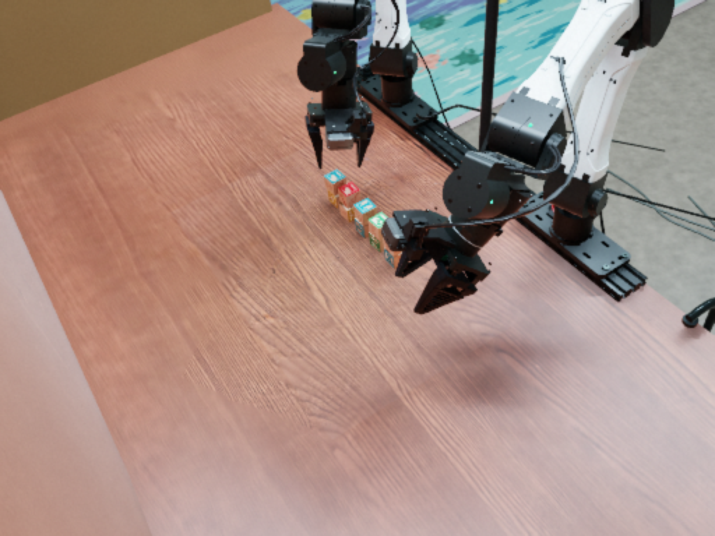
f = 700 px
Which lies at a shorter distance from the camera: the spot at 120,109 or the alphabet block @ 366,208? The alphabet block @ 366,208
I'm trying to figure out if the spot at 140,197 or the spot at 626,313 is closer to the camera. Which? The spot at 626,313
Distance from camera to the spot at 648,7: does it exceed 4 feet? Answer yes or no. No
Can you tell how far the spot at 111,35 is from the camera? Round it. Roughly 5 feet
